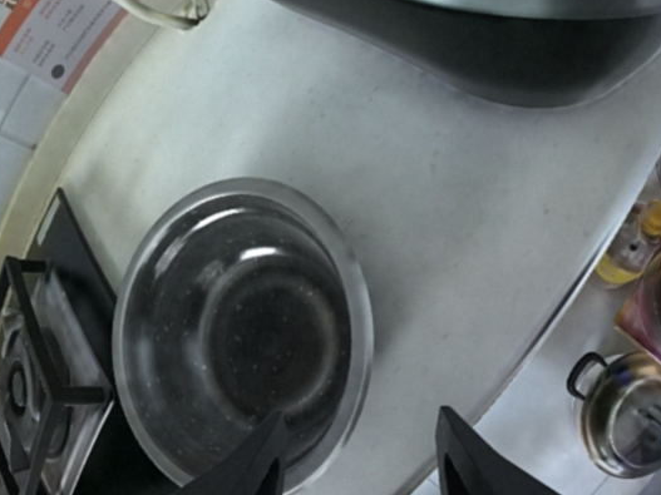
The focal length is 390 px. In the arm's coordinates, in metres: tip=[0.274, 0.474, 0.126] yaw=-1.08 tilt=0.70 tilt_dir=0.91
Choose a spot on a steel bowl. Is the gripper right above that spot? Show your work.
Steel bowl: pixel (289, 328)
Where the gripper would land: (417, 393)
Offset right in the picture ≈ -0.080 m
Offset up in the picture ≈ 0.037 m
Picture right, in the arm's axes = (cos(yaw), sin(yaw)) = (cos(-1.08), sin(-1.08)) = (0.471, -0.882)
Picture up, in the arm's axes = (-sin(yaw), cos(yaw)) = (0.882, 0.471)
Move = offset right × picture right + offset up × picture up = -0.080 × (0.471, -0.882) + 0.037 × (0.882, 0.471) = (-0.005, 0.088) m
Target = tip + move = (0.274, 0.474) + (-0.005, 0.088) = (0.269, 0.562) m
Length of the move = √((-0.005)² + 0.088²) = 0.088 m
Lined up (within 0.02 m)? 0.088 ≥ 0.02, so no
